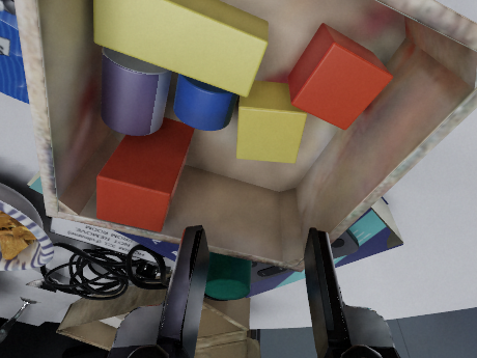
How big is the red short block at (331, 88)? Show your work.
Actual span ≈ 3.6 cm
Endpoints: (315, 116), (360, 44)
Span in the image = sqrt((360 - 315)^2 + (116 - 44)^2) = 85 px
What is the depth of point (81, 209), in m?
0.129
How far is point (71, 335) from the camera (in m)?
0.416
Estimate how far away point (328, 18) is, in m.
0.119
